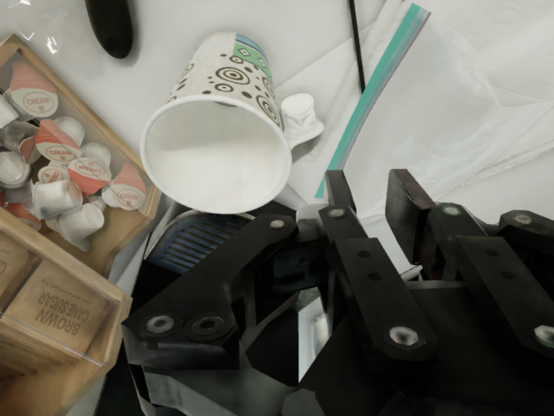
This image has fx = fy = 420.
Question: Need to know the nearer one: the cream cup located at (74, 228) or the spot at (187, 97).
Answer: the spot at (187, 97)

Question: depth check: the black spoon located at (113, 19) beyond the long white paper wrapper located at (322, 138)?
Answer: no

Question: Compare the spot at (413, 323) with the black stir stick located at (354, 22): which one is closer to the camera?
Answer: the spot at (413, 323)

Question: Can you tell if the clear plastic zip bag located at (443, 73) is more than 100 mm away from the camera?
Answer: yes

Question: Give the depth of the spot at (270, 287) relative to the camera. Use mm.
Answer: 124 mm

